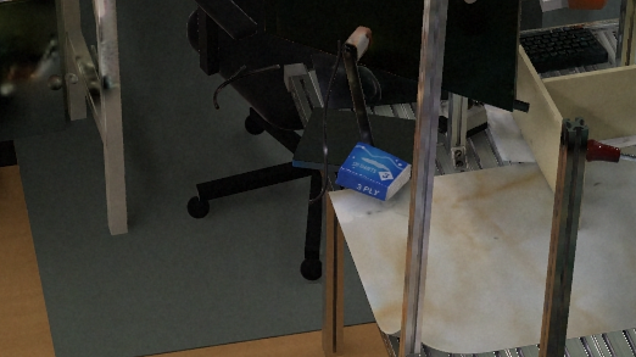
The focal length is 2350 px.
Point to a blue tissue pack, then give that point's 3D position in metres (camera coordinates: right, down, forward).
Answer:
(360, 172), at (0.080, -0.012, 4.492)

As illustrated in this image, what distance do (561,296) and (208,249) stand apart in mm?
2164

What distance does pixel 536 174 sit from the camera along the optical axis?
14.992 ft

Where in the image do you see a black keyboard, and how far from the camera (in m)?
[550, 45], 4.867 m

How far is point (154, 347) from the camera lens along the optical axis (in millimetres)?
5266

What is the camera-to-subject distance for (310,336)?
530.2cm

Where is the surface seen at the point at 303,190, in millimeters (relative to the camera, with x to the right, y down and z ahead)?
(-34, 30, 5703)

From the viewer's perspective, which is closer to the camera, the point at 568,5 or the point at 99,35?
the point at 99,35

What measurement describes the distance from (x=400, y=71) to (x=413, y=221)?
2.021 ft

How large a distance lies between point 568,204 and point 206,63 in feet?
6.822

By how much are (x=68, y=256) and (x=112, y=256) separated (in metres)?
0.103

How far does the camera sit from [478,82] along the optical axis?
4.414m

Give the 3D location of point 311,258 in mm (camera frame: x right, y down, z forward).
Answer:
(-15, 185, 5425)

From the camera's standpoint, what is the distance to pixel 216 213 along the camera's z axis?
221.83 inches

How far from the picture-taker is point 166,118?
19.451ft

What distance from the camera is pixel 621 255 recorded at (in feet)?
14.376

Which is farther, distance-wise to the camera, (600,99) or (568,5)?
(568,5)

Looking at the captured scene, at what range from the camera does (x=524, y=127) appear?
15.235ft

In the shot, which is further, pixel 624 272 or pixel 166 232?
pixel 166 232
